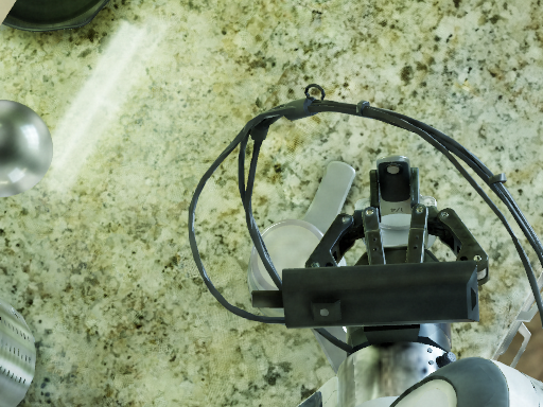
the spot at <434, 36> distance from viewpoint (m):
1.60
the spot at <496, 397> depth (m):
1.11
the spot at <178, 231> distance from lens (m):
1.58
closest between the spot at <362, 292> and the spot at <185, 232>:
spot at <362, 292>
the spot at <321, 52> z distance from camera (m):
1.61
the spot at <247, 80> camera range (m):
1.61
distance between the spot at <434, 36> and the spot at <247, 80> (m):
0.17
